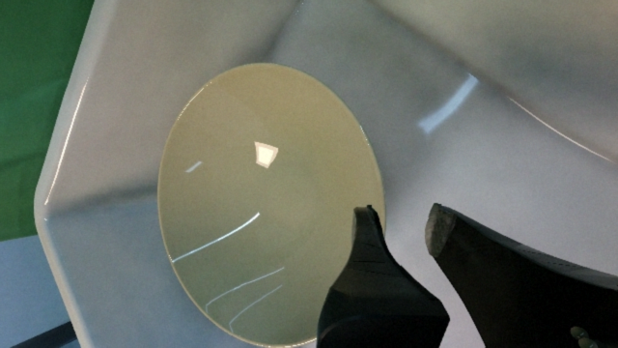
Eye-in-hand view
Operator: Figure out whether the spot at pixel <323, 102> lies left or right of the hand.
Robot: Hmm, left.
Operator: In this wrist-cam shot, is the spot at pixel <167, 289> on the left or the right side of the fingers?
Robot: Left.
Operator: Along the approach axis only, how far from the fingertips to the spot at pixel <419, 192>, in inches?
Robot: Roughly 3.3 in.
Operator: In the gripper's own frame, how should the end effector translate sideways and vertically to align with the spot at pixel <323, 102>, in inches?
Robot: The in-plane displacement from the gripper axis to the spot at pixel <323, 102> amounts to 1.4 in to the left and 1.7 in up.
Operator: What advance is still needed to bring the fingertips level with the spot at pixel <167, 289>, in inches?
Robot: The spot at pixel <167, 289> is 3.2 in ahead.
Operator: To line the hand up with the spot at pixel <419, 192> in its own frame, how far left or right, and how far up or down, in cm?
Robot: To center the spot at pixel <419, 192> on the tool axis, the gripper moves 5.2 cm to the right and 3.3 cm down.
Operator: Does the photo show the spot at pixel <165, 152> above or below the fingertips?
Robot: In the photo, the spot at pixel <165, 152> is above the fingertips.
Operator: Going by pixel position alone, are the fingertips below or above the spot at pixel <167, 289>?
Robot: The fingertips appear above the spot at pixel <167, 289> in the frame.
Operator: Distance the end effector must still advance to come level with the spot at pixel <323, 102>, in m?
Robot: 0.080 m.
